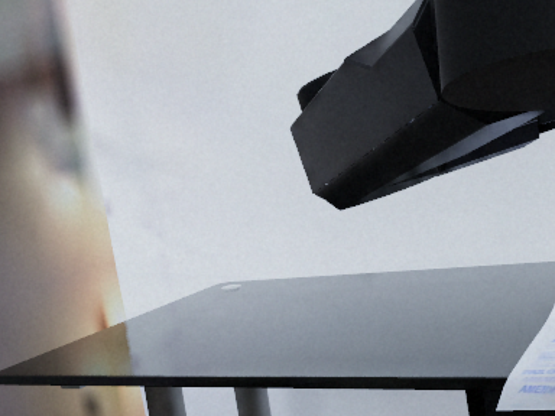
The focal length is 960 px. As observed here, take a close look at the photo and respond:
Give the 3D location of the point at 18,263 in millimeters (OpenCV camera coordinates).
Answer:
(-477, 102, 1719)

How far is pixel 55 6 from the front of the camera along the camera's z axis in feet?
5.215

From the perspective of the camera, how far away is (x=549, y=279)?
1.123 metres

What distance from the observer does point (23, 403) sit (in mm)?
1766

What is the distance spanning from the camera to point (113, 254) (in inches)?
63.35

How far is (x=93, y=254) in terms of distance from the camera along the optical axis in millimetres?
1630

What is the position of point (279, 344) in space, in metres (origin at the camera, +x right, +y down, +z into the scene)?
(0.000, 0.140, 0.990)

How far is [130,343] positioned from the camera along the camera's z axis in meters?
1.109

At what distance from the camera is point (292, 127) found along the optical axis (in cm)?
83.3

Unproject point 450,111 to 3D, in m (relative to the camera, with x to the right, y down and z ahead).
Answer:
(0.092, -0.052, 0.535)

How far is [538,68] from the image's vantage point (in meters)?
0.432

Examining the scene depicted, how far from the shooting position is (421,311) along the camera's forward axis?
1.052 meters
